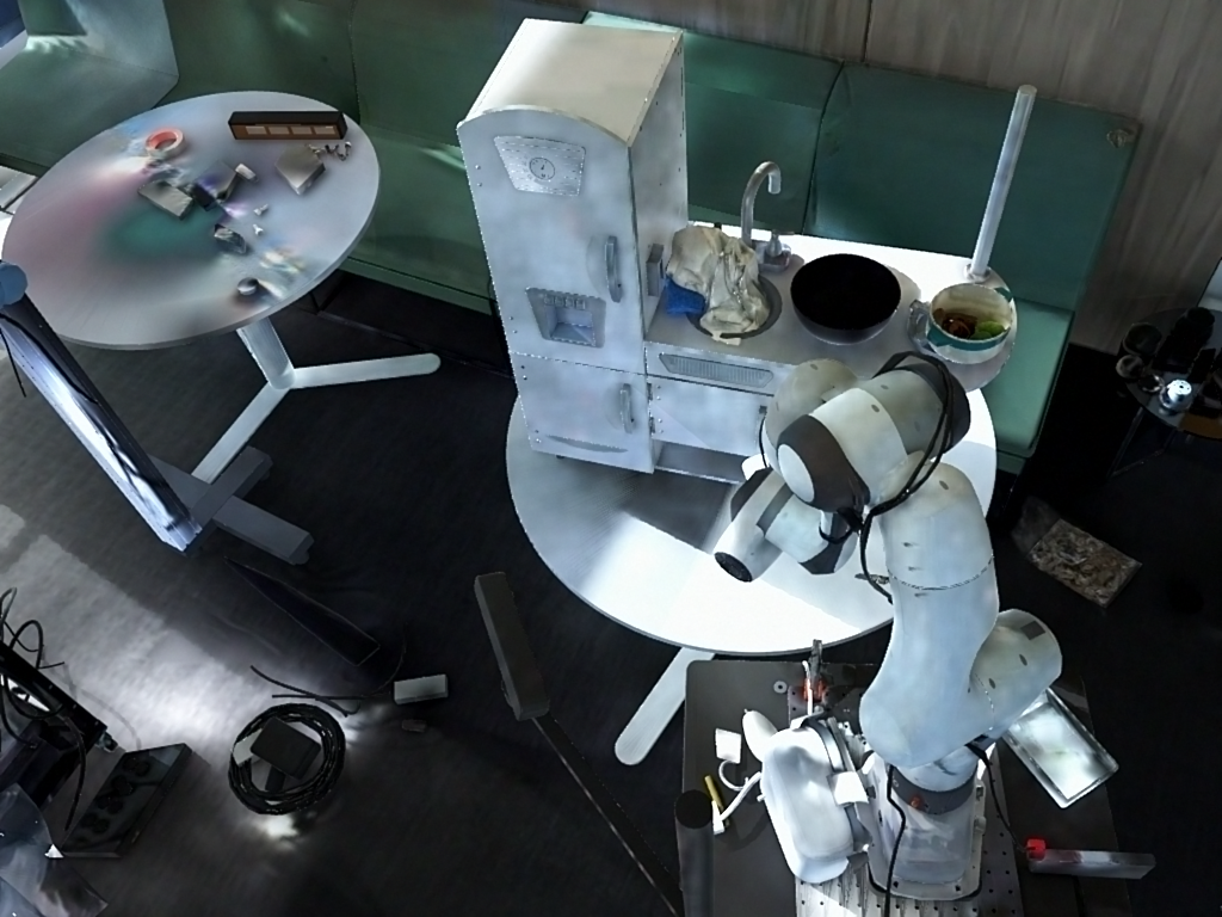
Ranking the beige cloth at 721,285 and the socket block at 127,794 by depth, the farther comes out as the socket block.
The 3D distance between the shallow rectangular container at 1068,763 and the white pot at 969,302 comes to 71 cm.
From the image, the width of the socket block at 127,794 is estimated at 15 cm.
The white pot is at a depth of 166 cm.
